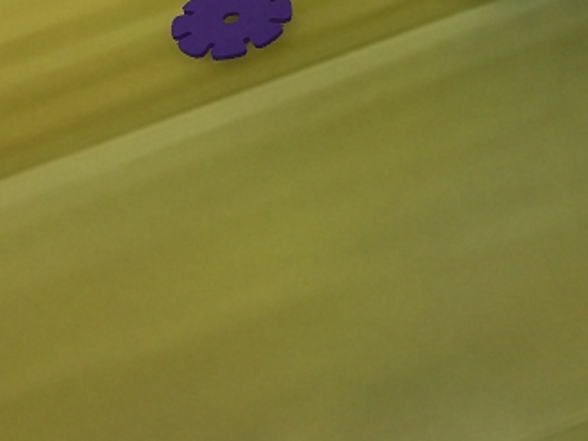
| depth to pixel 188,34 | 21.8 cm |
| real distance pixel 274,6 to pixel 224,13 | 1.4 cm |
| estimated depth of pixel 272,33 | 21.0 cm |
| depth to pixel 270,31 | 21.0 cm |
| dist pixel 272,33 to pixel 235,52 | 1.1 cm |
| pixel 270,31 → pixel 238,52 length | 1.1 cm |
| depth of pixel 238,52 | 20.7 cm |
| pixel 235,52 depth value | 20.7 cm |
